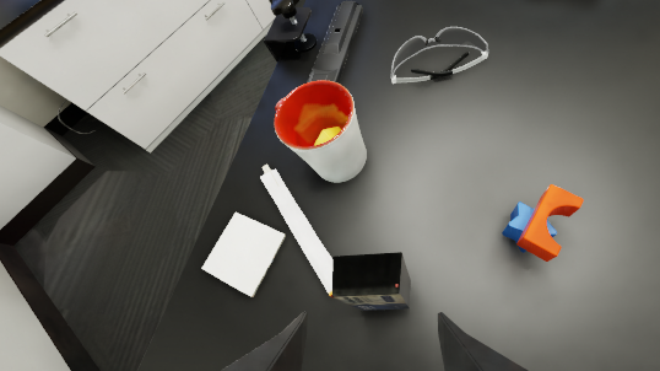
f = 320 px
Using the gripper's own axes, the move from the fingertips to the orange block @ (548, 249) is 15.2 cm to the right, 2.5 cm up and 9.0 cm forward.
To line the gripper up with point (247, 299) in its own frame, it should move 14.4 cm to the left and 4.9 cm down.
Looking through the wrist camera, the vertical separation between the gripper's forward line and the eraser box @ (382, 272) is 1.5 cm up.
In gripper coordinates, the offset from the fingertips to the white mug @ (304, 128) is 8.2 cm to the left, 15.4 cm up and 20.1 cm forward.
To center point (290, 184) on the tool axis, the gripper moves 10.8 cm to the left and 8.5 cm up.
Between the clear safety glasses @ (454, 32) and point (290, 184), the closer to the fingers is point (290, 184).
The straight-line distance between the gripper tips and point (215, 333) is 27.6 cm.
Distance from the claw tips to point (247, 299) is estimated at 25.2 cm.
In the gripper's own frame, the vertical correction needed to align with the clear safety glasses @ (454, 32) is 30.8 cm up.
